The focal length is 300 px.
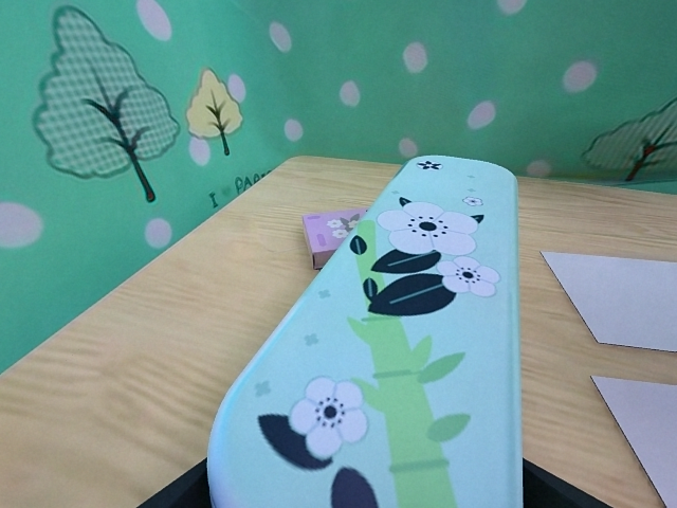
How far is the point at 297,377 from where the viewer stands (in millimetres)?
78

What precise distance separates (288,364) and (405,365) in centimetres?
3.1

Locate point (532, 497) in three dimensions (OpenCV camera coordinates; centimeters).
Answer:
(4.4, 5.5, 6.8)

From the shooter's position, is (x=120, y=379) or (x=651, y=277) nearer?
(x=120, y=379)

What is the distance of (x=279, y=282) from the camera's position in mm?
214

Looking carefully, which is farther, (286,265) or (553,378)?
(286,265)

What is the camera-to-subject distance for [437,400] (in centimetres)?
7.2

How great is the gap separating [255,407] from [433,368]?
0.046m

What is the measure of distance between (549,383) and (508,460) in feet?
0.377

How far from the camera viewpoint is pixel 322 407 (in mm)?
71

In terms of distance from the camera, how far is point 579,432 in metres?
0.132

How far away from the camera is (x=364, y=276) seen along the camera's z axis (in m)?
0.108

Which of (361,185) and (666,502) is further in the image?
(361,185)

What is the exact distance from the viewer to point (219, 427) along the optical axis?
0.227 feet

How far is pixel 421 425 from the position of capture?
0.223 feet

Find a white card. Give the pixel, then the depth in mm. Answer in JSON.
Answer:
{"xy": [641, 298], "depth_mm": 195}

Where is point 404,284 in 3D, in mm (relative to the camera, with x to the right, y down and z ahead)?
(23, 11, 105)

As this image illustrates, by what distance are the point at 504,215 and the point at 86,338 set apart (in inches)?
9.41
